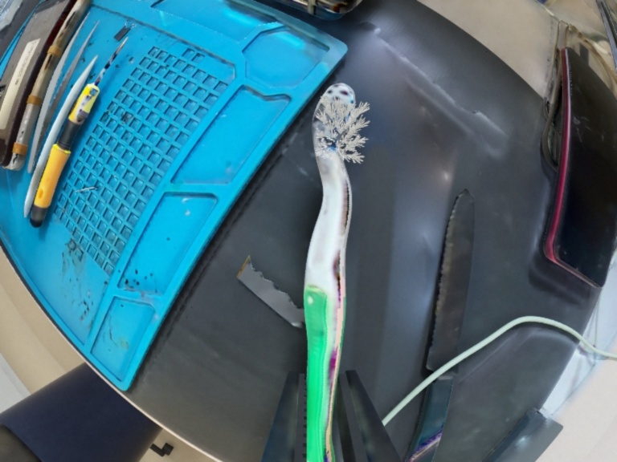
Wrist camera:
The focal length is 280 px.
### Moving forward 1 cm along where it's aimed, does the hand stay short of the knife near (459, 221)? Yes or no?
yes

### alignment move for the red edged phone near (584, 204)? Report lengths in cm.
right 16.1 cm, up 8.2 cm

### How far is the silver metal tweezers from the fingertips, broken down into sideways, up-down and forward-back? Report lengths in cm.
left 18.6 cm, up 14.2 cm, forward 2.6 cm

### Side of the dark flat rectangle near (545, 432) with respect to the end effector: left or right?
right

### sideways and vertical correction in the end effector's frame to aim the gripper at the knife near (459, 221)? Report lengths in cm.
right 6.9 cm, up 7.0 cm

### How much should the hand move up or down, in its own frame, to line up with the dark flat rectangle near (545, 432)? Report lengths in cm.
down 9.2 cm

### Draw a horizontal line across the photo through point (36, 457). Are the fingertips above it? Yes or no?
yes

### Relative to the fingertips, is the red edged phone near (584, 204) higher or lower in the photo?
higher

